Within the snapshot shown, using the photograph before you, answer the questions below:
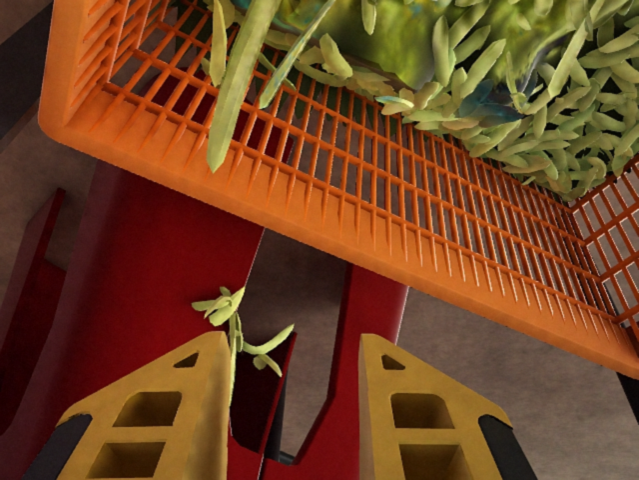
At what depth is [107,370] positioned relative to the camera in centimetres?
34.1

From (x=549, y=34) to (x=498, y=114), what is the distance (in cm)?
8.0

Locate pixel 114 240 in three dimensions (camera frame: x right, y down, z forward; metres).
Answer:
(-0.169, 0.000, 0.399)

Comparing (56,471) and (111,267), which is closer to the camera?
(56,471)

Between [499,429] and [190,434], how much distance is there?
0.179 feet

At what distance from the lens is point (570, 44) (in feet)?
1.146

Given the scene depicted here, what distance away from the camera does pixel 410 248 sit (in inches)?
14.56

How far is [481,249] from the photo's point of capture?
416mm

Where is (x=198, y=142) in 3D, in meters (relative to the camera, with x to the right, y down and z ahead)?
(-0.080, -0.064, 0.321)

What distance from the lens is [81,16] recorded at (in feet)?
0.761

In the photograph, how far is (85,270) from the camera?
40.2 centimetres

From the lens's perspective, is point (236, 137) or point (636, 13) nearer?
point (636, 13)

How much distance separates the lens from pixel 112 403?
0.302ft

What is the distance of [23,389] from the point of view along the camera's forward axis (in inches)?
23.15

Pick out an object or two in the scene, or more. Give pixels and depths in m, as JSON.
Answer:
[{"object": "orange crate", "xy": [338, 213], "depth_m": 0.352}]

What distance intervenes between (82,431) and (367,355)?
0.057 m

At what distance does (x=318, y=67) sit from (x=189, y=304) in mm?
244

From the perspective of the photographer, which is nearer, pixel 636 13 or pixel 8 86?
pixel 8 86
